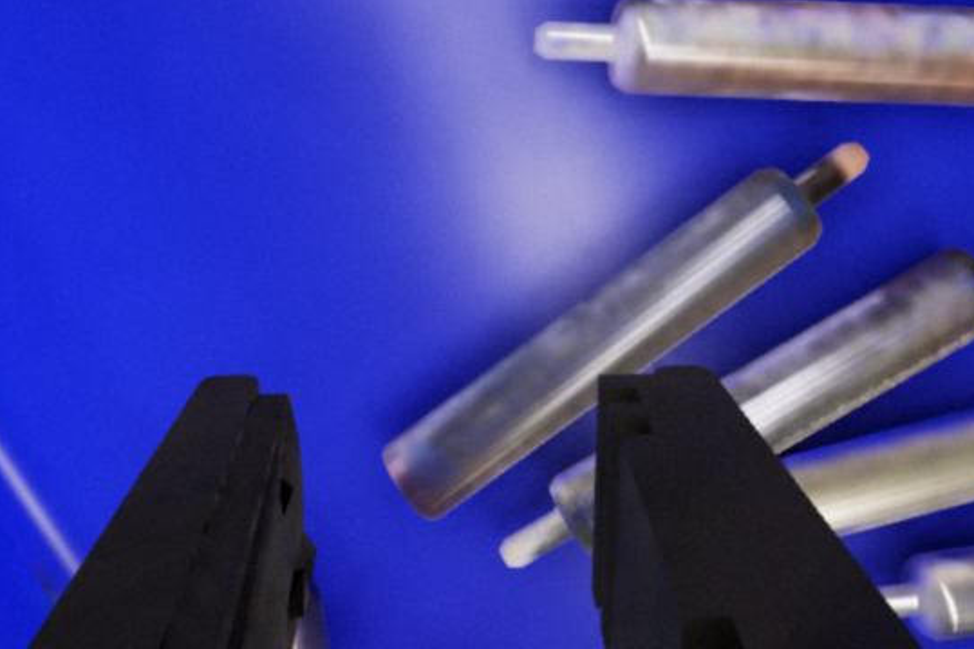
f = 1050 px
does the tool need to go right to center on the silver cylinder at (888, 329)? Yes.
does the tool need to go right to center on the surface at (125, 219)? No.
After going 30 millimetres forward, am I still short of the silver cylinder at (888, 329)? Yes.
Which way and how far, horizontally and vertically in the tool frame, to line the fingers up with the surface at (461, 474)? Right by 1 millimetre, down by 25 millimetres.
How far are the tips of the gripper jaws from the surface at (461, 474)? 51 millimetres.
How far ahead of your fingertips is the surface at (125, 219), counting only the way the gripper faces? 56 millimetres.
